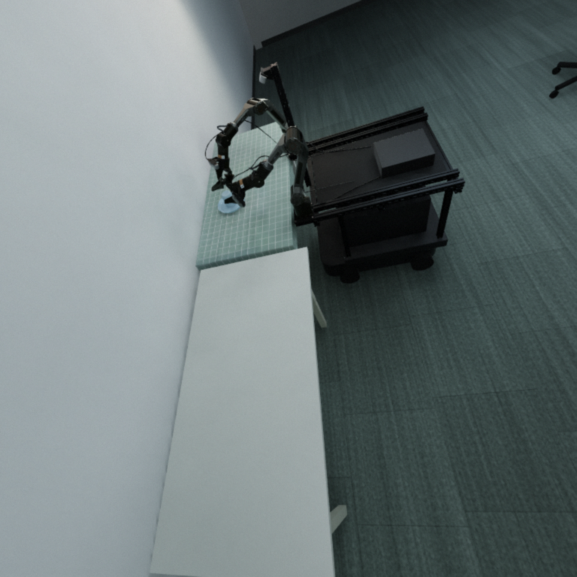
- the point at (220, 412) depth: 1.10 m
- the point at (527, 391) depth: 1.45 m
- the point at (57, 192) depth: 0.88 m
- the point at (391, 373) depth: 1.69 m
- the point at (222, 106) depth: 2.63 m
